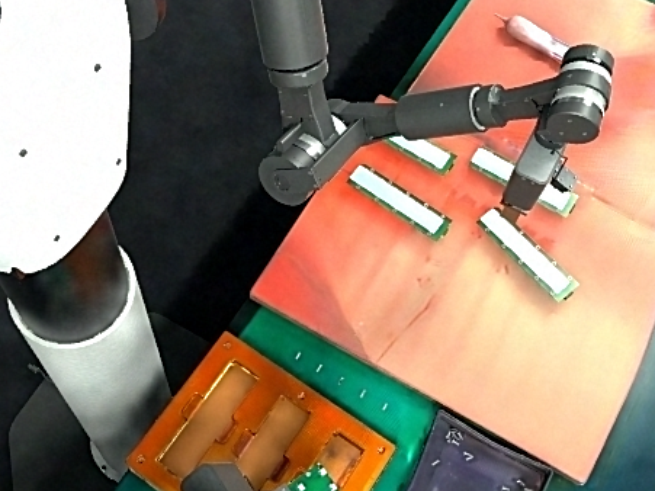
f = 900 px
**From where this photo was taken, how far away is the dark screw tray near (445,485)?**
1.25 m.

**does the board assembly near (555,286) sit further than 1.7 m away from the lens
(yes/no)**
No.

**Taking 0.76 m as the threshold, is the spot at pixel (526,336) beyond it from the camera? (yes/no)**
Yes.

